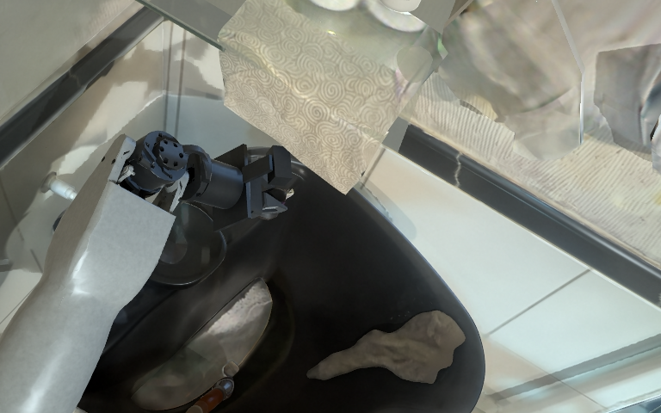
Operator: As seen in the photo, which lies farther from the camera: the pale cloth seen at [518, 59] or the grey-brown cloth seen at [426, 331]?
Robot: grey-brown cloth
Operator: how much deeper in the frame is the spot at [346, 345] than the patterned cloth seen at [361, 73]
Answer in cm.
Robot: 37.6
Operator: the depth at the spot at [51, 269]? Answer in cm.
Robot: 69.6
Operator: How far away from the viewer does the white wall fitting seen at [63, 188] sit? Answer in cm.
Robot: 109.3
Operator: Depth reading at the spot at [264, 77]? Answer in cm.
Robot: 71.1
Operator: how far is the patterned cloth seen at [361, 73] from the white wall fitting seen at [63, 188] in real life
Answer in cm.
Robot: 61.9
